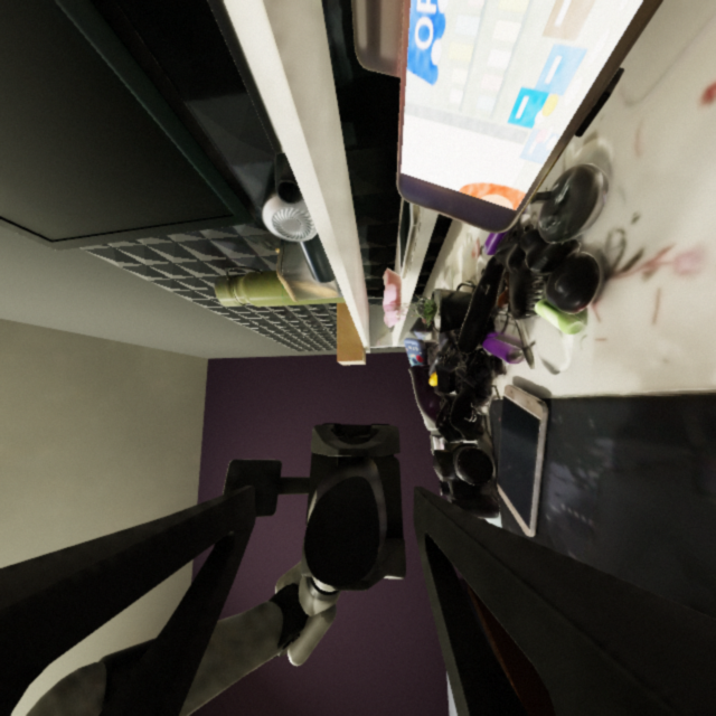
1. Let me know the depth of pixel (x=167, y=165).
8.2 inches.
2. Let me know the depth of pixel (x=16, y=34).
5.2 inches.
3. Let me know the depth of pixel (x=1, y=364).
43.3 inches.
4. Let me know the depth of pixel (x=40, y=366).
48.2 inches.
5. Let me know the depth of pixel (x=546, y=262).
7.9 inches.
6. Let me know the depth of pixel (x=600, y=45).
2.8 inches.
